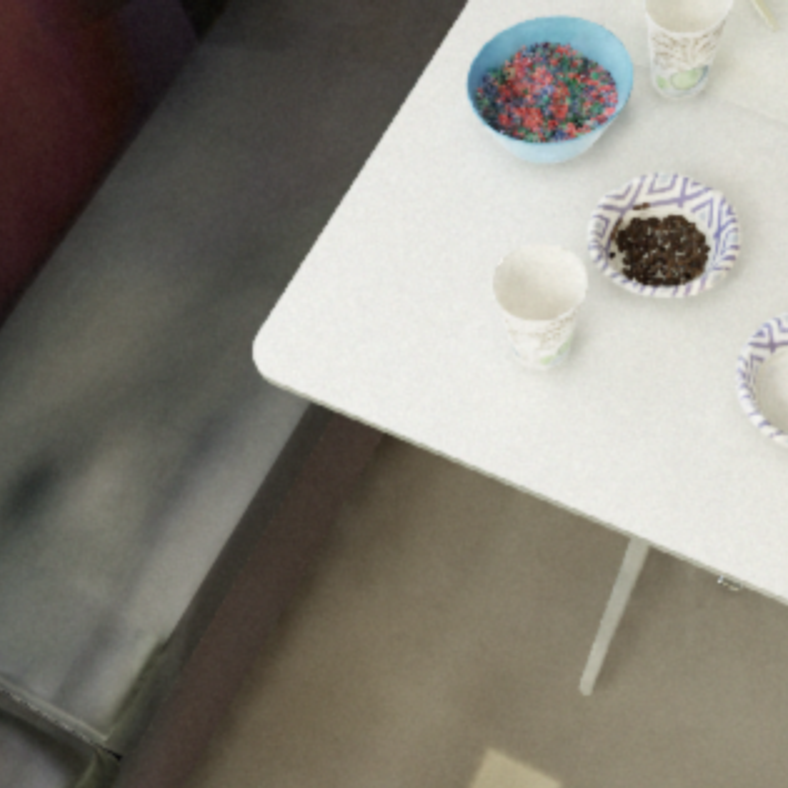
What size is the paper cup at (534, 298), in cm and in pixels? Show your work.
True size ≈ 12.5 cm
Edges: (515, 359), (552, 242)
Size in the image = √((552 − 515)² + (359 − 242)²) = 123 px
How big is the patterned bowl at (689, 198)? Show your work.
True size ≈ 15.1 cm
Edges: (585, 235), (739, 235)
Size in the image = 739 − 585 = 154 px
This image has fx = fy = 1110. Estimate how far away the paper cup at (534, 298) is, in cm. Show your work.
Distance from the camera = focal length × true size / size in the image = 1110 × 12.5 / 123 = 112.8 cm
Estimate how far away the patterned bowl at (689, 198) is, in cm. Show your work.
Distance from the camera = focal length × true size / size in the image = 1110 × 15.1 / 154 = 108.8 cm
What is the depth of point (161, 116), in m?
1.666
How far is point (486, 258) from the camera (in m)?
1.179
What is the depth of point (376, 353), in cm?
115.5
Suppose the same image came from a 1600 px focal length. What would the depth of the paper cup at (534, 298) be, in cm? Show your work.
Distance from the camera = focal length × true size / size in the image = 1600 × 12.5 / 123 = 162.6 cm
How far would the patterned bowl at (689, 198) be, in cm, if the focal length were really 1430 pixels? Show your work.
Distance from the camera = focal length × true size / size in the image = 1430 × 15.1 / 154 = 140.2 cm
